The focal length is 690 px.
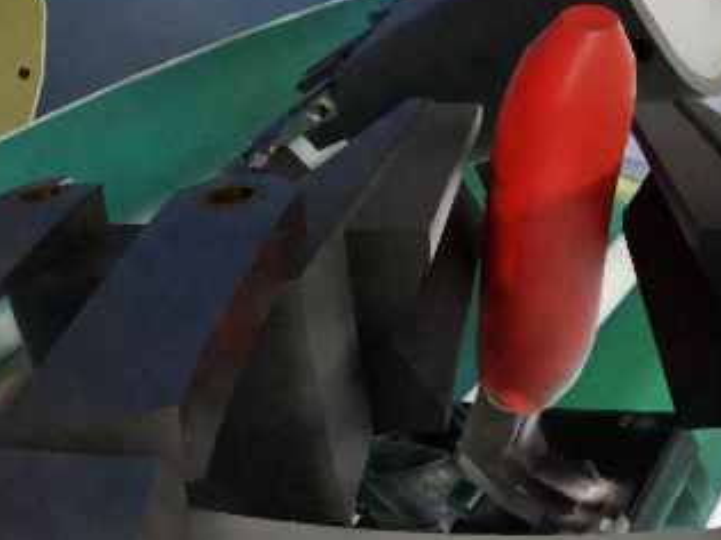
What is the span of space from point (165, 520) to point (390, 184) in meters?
0.050

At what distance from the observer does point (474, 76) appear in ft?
0.433

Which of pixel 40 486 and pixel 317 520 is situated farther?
pixel 317 520

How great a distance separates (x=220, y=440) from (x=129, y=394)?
29 mm

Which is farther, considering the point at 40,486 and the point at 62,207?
the point at 62,207

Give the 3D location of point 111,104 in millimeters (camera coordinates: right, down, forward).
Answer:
(-127, -76, 322)

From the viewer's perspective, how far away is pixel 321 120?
7.38 inches

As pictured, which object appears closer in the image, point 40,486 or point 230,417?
point 40,486

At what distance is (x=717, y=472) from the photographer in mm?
604

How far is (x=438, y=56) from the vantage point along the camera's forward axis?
0.137m

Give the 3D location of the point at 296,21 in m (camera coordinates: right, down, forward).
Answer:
(-0.042, -0.141, 0.383)

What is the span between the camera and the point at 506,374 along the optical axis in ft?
0.316

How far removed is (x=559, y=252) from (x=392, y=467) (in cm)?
9.8

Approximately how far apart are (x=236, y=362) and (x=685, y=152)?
0.059 metres

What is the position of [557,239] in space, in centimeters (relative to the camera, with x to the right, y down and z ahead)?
(2.3, -0.4, 7.8)

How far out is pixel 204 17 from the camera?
1134 mm

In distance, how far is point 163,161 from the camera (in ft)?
1.104

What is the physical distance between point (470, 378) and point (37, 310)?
398 millimetres

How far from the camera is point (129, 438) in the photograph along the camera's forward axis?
0.089 ft

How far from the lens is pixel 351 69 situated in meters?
0.169
